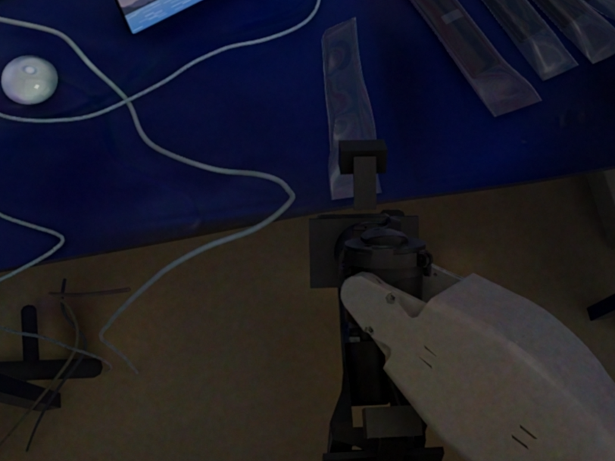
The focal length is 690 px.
From the surface at (105, 6) to the surface at (162, 295) it is 30.5 in.
From the surface at (472, 163) to the surface at (487, 230) it is 31.9 in.
From the surface at (407, 291) to the surface at (24, 287) it is 46.7 in.
Along the camera's viewing axis, the surface at (472, 163) is 30.5 in out.
The distance between the lens and the surface at (276, 169) is 30.1 in.
Weighing the surface at (24, 287) against the surface at (407, 291) for camera distance, the nearer is the surface at (407, 291).
The distance between the lens and the surface at (162, 295) is 58.1 in.
